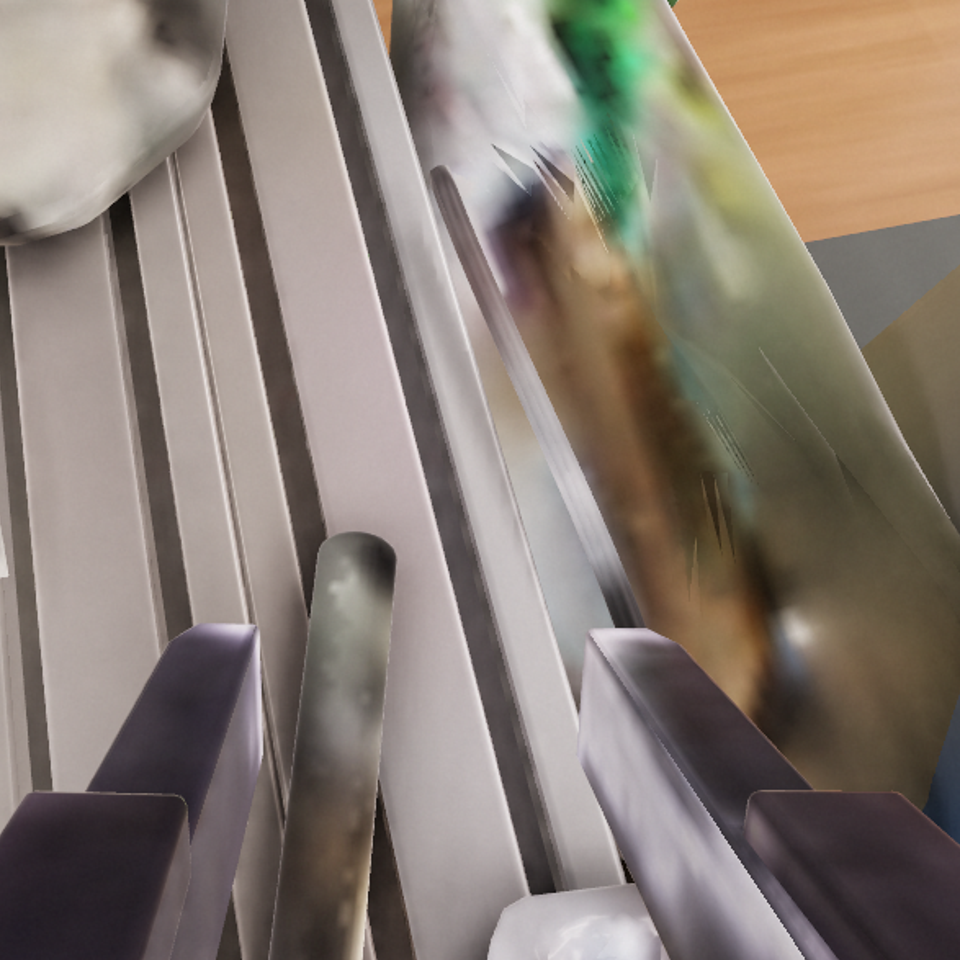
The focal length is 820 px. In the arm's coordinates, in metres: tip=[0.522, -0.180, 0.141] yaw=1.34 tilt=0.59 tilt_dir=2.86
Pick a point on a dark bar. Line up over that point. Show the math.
Dark bar: at (334, 720)
Where the gripper would land: (392, 735)
Error right in the picture ≈ -0.011 m
Error up in the picture ≈ 0.002 m
Picture right, in the arm's axes = (cos(yaw), sin(yaw)) = (cos(1.34), sin(1.34)) = (0.229, 0.973)
Picture up, in the arm's axes = (-sin(yaw), cos(yaw)) = (-0.973, 0.229)
Move = error right · picture right + error up · picture up = -0.011 · (0.229, 0.973) + 0.002 · (-0.973, 0.229) = (-0.004, -0.010) m
Target = tip + move = (0.522, -0.180) + (-0.004, -0.010) = (0.518, -0.190) m
Distance to move = √((-0.004)² + (-0.010)²) = 0.011 m
Lined up before the move (within 0.02 m)? 0.011 < 0.02, so yes
